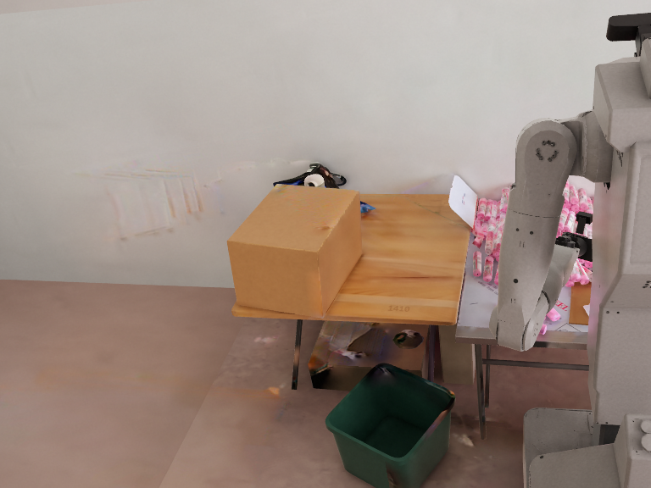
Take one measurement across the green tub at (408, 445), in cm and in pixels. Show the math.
Real size ≈ 38.9 cm
Opposite edges: (361, 479), (419, 377)
Apparent size = √((419 - 361)² + (479 - 377)²) = 117 px
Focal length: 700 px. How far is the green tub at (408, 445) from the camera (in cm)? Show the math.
Distance = focal length × real size / apparent size = 700 × 38.9 / 117 = 232.7 cm
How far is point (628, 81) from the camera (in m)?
1.243
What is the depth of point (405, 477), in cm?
217.9
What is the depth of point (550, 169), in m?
1.455
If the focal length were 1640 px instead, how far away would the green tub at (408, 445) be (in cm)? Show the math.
Distance = focal length × real size / apparent size = 1640 × 38.9 / 117 = 545.3 cm
